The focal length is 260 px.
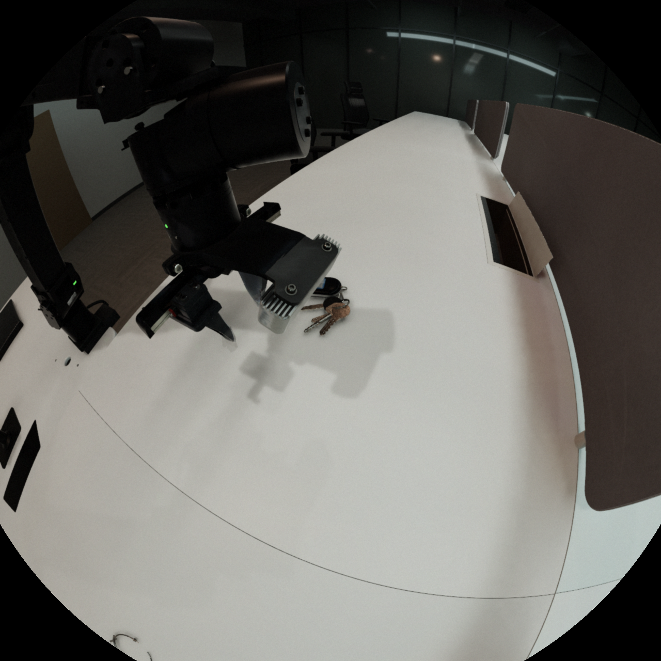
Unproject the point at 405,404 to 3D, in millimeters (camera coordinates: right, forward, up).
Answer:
(81, 270, -80)

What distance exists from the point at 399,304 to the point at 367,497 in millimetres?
250

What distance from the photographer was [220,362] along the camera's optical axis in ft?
1.01

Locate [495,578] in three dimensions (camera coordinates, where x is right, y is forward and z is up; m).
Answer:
(0.164, 0.140, -0.245)

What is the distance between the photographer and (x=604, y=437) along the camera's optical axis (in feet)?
0.54

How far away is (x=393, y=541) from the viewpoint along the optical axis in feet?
0.60

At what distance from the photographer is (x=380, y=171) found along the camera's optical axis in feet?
2.34

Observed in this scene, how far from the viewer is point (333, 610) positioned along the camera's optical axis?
14.1 centimetres

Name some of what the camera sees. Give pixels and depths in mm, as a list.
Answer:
- cable hatch lid (531, 230): 453 mm

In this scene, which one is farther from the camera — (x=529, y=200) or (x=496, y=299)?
(x=529, y=200)

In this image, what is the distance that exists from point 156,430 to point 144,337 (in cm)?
15.8

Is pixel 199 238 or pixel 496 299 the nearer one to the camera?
pixel 199 238

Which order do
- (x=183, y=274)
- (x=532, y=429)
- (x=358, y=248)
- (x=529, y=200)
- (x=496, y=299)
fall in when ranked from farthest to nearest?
(x=529, y=200)
(x=358, y=248)
(x=496, y=299)
(x=532, y=429)
(x=183, y=274)

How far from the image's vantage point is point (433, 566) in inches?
6.39

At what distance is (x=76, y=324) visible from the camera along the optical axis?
29.0 cm

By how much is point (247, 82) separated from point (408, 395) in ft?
0.98

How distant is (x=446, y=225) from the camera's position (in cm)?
50.0

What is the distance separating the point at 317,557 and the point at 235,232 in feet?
0.92
